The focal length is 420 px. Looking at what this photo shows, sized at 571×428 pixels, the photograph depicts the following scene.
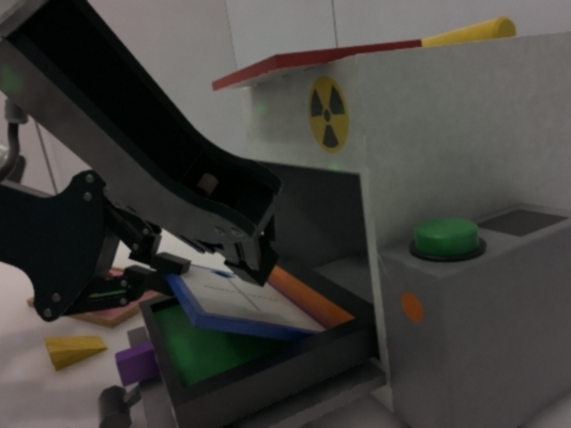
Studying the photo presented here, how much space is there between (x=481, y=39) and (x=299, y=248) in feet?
0.62

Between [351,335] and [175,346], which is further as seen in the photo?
[175,346]

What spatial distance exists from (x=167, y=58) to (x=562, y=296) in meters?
0.86

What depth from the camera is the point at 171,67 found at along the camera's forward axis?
886mm

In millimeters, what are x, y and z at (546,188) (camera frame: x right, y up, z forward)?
(146, 14, 234)

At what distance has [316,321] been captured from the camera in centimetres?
23.6

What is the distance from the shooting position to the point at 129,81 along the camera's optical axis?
12.6cm

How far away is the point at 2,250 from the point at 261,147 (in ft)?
0.54

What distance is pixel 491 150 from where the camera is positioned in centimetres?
21.0

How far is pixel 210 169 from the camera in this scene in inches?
6.29

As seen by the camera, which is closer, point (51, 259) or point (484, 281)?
point (484, 281)

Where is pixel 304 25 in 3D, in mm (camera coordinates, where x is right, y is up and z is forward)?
(29, 291, 649)

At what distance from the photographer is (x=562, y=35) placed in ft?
0.72

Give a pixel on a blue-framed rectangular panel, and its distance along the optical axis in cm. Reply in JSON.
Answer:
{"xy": [229, 304], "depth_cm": 21.4}

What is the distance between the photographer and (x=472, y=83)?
198 mm

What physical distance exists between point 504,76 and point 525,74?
16 mm

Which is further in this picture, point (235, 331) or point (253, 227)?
point (235, 331)

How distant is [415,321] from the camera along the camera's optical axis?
0.18 meters

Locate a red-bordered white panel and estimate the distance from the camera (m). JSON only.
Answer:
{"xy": [274, 66], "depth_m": 0.180}
